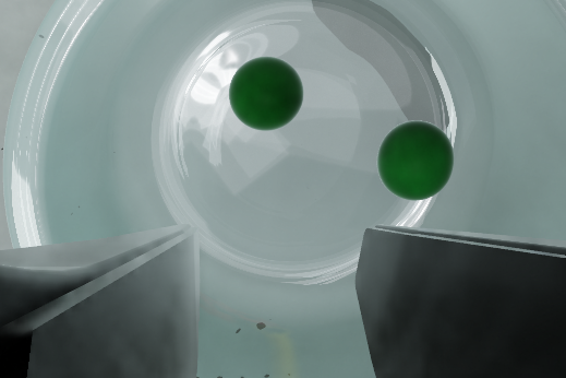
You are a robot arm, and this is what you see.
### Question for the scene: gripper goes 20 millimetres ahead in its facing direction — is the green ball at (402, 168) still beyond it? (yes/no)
yes

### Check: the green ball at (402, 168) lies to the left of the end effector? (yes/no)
no

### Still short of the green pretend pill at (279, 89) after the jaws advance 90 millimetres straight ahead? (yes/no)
no

